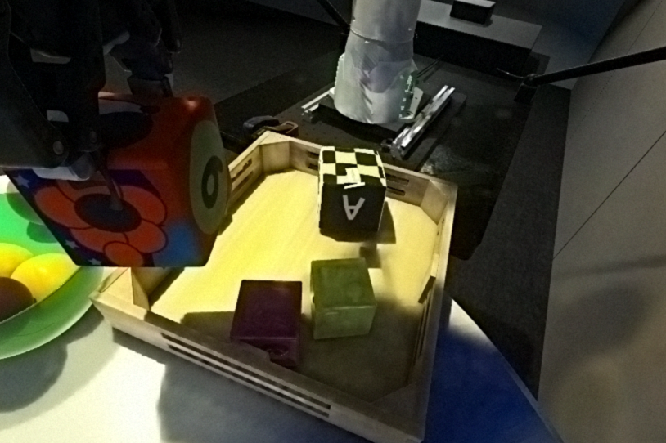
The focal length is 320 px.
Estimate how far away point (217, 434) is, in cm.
25.0
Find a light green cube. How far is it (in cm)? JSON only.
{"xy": [334, 285], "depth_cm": 29.3}
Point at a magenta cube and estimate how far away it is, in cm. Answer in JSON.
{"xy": [273, 326], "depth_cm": 26.1}
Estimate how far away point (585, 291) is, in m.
1.333
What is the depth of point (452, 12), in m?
1.096
